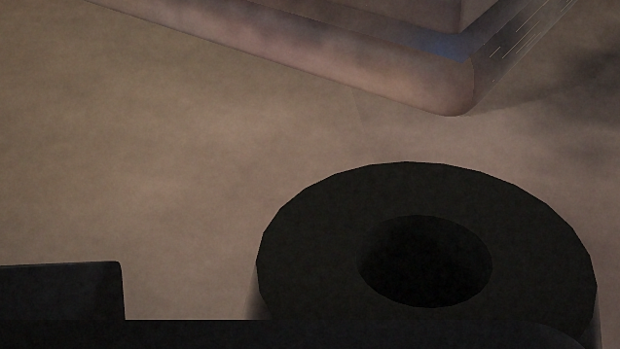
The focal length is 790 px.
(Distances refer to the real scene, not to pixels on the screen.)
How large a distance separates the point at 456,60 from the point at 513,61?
0.03 m

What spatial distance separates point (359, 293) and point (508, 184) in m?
0.03

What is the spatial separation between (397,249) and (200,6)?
15.8 centimetres

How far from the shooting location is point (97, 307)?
0.11 m

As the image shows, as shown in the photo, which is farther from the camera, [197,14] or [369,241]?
[197,14]

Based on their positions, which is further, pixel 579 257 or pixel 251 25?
pixel 251 25

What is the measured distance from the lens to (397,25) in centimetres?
21.9

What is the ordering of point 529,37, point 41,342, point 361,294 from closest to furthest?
point 41,342 < point 361,294 < point 529,37

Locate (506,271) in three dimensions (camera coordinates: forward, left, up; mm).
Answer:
(101, -25, -13)

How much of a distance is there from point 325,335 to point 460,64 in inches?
6.88

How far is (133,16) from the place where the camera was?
0.27 m

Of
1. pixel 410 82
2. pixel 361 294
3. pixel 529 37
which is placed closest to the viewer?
pixel 361 294

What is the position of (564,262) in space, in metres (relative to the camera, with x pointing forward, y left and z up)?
(0.102, -0.033, -0.012)

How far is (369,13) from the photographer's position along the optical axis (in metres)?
0.23

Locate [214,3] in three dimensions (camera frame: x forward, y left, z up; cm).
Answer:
(24.6, 3.0, 5.4)

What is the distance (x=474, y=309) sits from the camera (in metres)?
0.10

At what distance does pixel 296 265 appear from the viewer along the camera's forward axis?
0.10 m

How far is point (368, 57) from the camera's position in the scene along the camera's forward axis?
22.1 centimetres

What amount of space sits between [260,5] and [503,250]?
15.3 centimetres

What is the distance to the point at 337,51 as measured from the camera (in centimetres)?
22.6

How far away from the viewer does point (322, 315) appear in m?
0.10

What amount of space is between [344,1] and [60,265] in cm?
15.0

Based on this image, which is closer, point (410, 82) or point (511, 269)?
point (511, 269)
